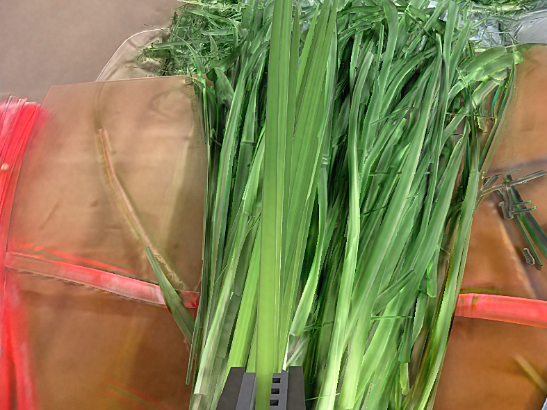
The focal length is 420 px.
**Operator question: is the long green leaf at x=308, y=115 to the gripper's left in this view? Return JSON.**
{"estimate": false}

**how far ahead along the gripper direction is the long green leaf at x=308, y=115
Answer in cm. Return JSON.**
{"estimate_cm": 18.5}

